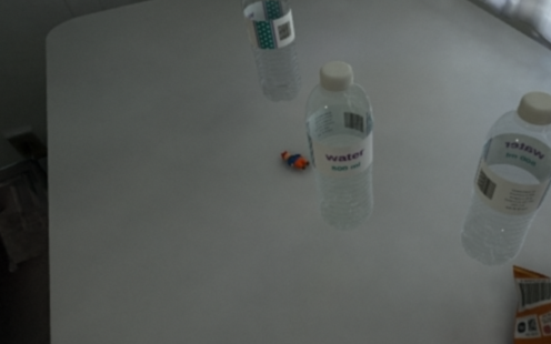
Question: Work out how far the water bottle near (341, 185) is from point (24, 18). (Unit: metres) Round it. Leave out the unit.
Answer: 1.21

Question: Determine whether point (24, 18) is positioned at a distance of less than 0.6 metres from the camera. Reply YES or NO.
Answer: NO

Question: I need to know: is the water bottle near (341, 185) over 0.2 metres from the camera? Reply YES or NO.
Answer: YES

